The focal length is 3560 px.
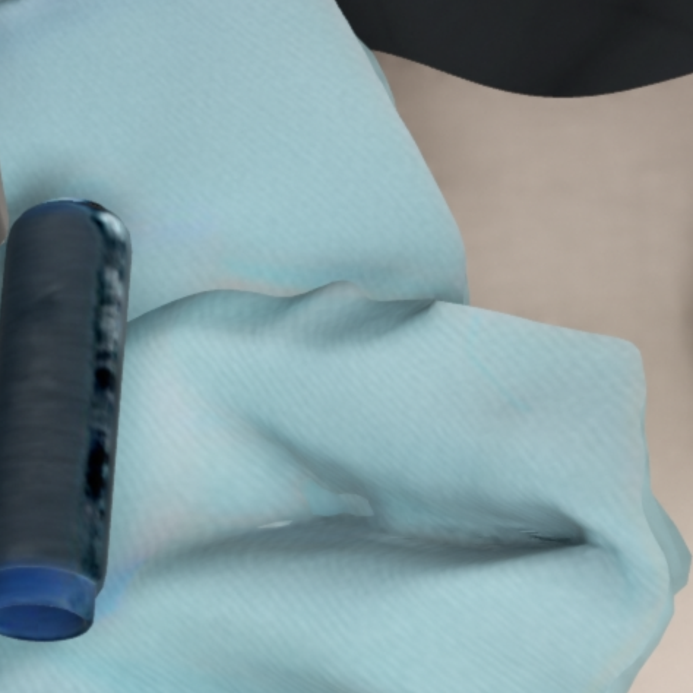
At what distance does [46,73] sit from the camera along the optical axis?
1.709 ft

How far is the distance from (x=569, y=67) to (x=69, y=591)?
0.449 ft

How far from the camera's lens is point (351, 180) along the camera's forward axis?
0.510 meters

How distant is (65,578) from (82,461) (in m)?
0.017

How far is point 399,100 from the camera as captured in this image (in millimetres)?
621

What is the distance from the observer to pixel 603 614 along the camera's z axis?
46.0 cm

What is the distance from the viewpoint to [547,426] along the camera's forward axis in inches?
18.57

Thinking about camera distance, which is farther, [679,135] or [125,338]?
[679,135]

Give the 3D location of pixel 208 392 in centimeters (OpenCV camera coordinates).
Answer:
(-1.9, 0.6, 49.6)

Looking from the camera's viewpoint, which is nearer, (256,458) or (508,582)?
(508,582)

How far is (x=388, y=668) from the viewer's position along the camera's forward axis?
0.462 metres

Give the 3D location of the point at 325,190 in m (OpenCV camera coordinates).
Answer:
(-0.003, -0.022, 0.511)

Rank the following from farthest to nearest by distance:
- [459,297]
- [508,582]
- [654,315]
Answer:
1. [654,315]
2. [459,297]
3. [508,582]

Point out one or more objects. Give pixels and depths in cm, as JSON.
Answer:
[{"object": "dark thread spool", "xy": [35, 465], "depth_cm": 47.0}]

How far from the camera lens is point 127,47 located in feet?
1.700

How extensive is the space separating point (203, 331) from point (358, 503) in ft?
0.108

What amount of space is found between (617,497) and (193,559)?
0.058 meters

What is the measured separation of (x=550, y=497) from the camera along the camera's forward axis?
0.467 metres
